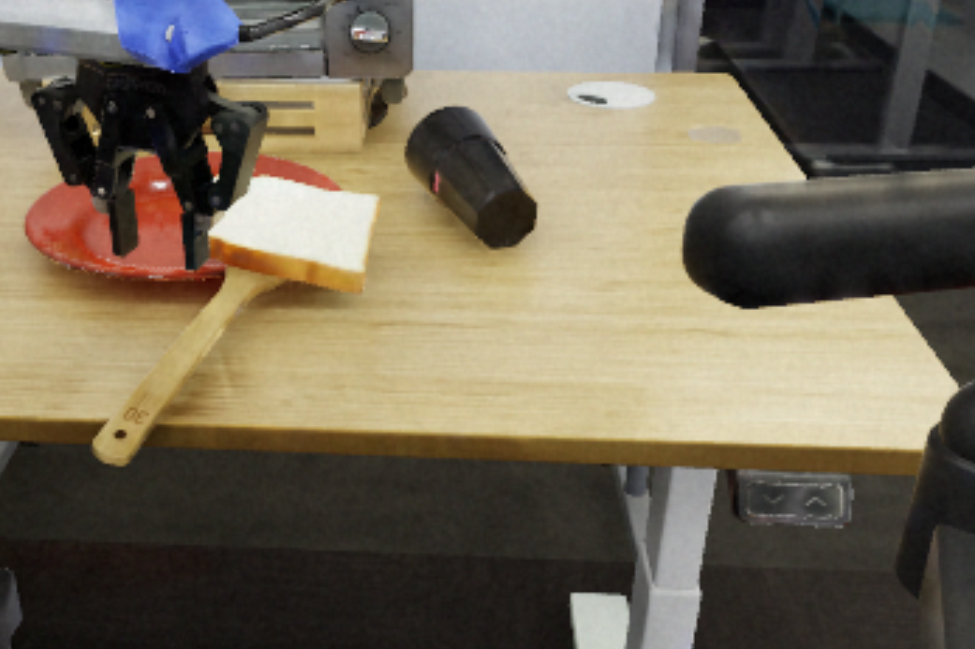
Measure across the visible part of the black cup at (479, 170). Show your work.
Physical size: about 6.5 cm
Edges: (443, 207), (502, 149)
Size in the image = sqrt((502 - 443)^2 + (207 - 149)^2) = 83 px
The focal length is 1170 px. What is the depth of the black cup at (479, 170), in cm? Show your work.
Depth = focal length * physical size / size in the image = 1170 * 6.5 / 83 = 91.6 cm
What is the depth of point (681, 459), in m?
0.680
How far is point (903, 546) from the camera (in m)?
0.350
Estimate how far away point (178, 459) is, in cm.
208.8
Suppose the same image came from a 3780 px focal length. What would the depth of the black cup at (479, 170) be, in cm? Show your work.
Depth = focal length * physical size / size in the image = 3780 * 6.5 / 83 = 296.0 cm
